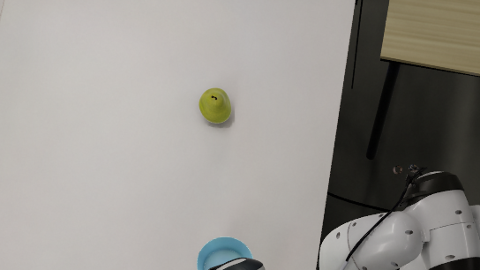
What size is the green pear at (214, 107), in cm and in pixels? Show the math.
Physical size ≈ 8.0 cm
Opposite edges: (210, 88), (219, 123)
Size in the image = √((219 - 210)² + (123 - 88)²) = 36 px
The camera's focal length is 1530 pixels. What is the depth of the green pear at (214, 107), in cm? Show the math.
Depth = focal length × physical size / size in the image = 1530 × 8.0 / 36 = 340.0 cm
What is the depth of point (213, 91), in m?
3.379
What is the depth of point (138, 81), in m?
3.466
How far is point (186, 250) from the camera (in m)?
3.335
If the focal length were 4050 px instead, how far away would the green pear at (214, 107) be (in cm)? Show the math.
Depth = focal length × physical size / size in the image = 4050 × 8.0 / 36 = 900.0 cm
